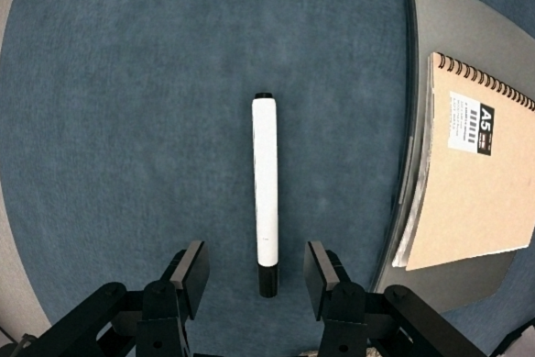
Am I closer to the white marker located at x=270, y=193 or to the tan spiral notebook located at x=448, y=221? The white marker
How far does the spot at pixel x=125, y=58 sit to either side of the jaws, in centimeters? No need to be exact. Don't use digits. Ten centimetres to the left
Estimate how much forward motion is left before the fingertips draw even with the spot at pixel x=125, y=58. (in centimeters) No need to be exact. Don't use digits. Five centimetres
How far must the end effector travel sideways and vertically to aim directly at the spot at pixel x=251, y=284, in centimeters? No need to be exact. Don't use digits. One centimetre to the left and six centimetres down
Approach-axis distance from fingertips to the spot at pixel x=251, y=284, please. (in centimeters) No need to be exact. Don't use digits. Five centimetres
